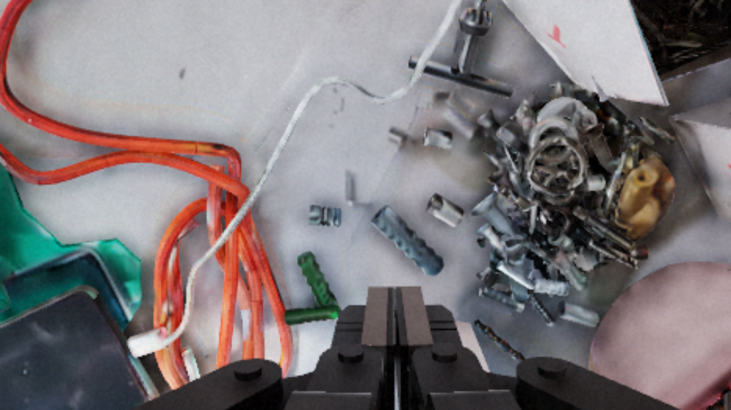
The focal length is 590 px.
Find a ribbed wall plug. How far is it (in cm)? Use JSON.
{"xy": [381, 221], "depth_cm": 28.2}
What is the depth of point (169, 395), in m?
0.097
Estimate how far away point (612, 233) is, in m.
0.272
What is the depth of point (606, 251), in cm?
27.2
